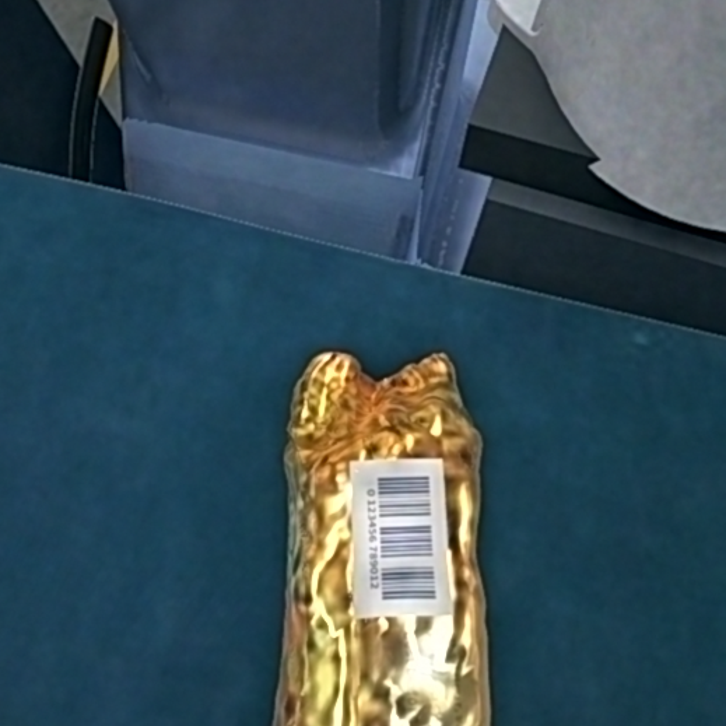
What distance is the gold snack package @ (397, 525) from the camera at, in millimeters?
About 127 mm
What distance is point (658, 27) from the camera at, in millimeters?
About 157 mm
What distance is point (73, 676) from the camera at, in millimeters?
About 156 mm
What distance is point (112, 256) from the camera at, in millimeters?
About 205 mm
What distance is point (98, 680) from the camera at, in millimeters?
About 155 mm
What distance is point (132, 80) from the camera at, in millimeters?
About 413 mm
